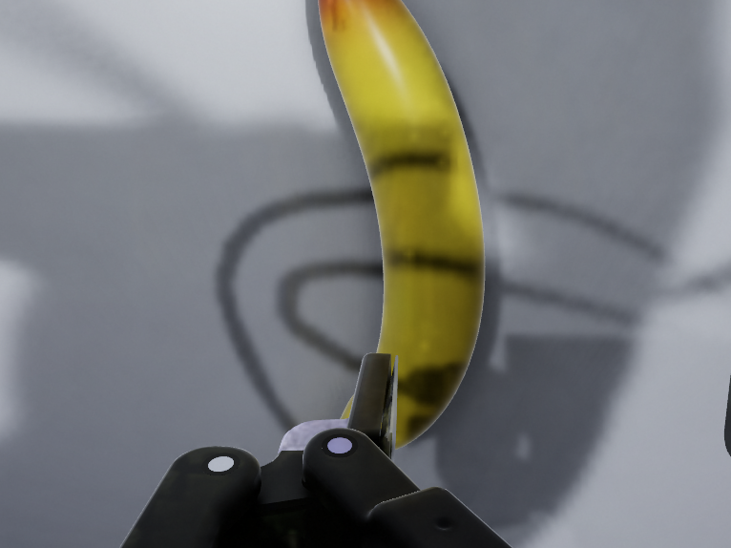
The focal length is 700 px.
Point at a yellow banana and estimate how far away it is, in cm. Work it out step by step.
Location: (421, 212)
Endpoints: (374, 201), (475, 184)
Apparent size = sqrt((475 - 374)^2 + (201 - 184)^2) = 102 px
Actual size ≈ 3.4 cm
Depth = focal length * actual size / apparent size = 700 * 3.4 / 102 = 23.3 cm
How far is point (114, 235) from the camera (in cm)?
23.4
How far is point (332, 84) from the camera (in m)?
0.24
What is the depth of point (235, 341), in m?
0.26
